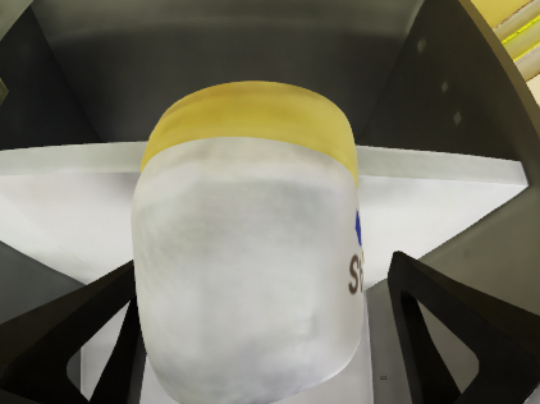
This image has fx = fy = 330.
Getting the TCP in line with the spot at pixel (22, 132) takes 24 cm to the left and 3 cm up.
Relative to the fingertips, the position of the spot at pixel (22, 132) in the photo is higher.
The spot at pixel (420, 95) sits 22 cm from the gripper's fingertips.
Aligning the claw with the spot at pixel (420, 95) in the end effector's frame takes 13 cm to the right and 3 cm up.
